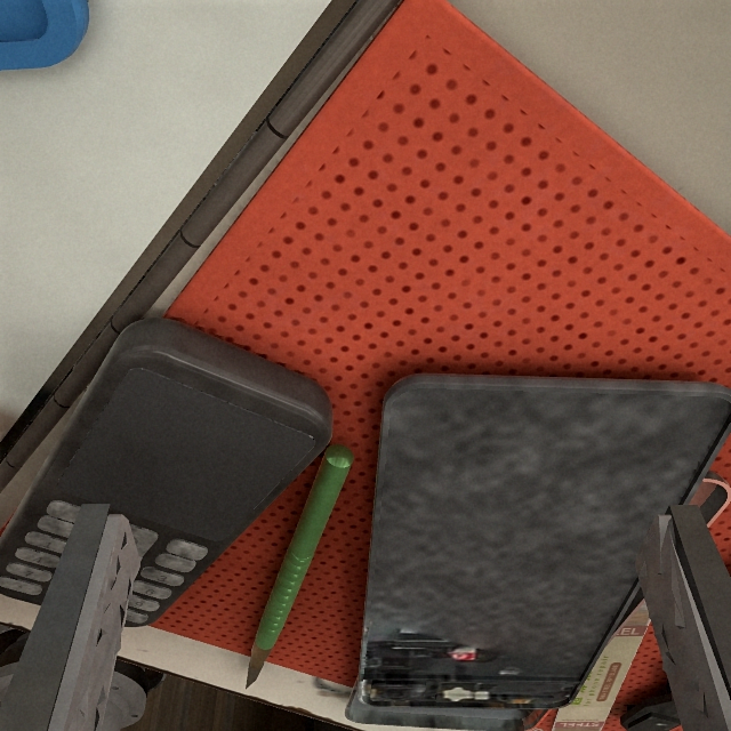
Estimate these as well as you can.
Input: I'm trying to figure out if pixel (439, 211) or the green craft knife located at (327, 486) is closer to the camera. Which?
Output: pixel (439, 211)
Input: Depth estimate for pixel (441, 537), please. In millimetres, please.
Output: 193
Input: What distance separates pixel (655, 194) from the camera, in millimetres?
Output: 134
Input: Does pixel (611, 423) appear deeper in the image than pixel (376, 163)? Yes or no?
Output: yes
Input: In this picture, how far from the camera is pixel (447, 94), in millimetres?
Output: 121
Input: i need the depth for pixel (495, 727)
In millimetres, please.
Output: 291
